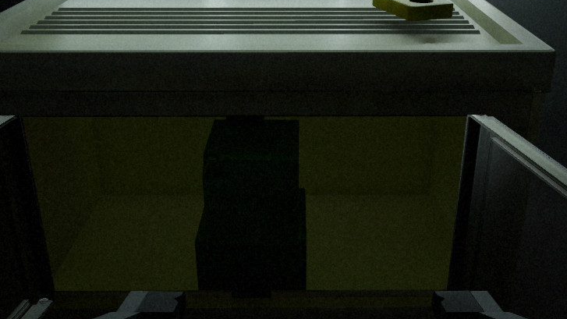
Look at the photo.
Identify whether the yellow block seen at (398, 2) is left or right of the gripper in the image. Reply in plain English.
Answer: With the gripper as reference, the yellow block seen at (398, 2) sits to the right.
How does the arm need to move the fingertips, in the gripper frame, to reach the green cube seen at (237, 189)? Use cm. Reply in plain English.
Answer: Seen from the gripper's frame, the fingertips reach the green cube seen at (237, 189) by moving 3cm to the left, 0cm up and 14cm forward.
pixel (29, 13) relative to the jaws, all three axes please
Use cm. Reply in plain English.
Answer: Expressed in the hand's own frame, the displacement to pixel (29, 13) is 15cm to the left, 9cm up and 19cm forward.
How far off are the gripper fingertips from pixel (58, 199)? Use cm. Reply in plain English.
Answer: Right now, pixel (58, 199) is 27cm from the gripper tips.
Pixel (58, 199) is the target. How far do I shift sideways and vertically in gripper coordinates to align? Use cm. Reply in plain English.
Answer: The in-plane displacement from the gripper axis to pixel (58, 199) amounts to 16cm to the left and 2cm down.
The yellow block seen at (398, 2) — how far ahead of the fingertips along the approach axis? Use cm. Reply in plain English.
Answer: In the pointing direction, the distance still to close between the jaws and the yellow block seen at (398, 2) is 17cm.
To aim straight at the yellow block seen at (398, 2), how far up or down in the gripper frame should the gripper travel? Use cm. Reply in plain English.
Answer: The gripper-frame vertical offset from the gripper line to the yellow block seen at (398, 2) comes out to 10cm up.
